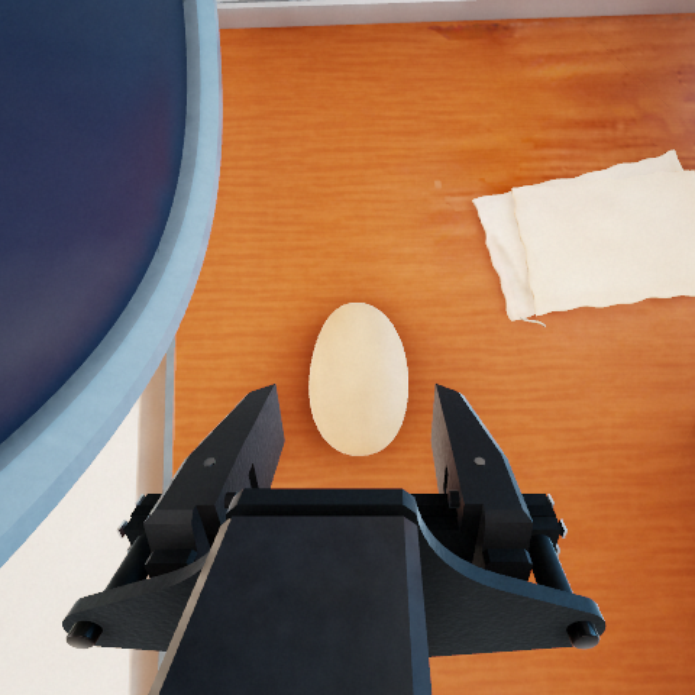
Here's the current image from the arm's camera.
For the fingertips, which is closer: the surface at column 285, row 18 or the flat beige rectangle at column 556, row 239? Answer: flat beige rectangle at column 556, row 239
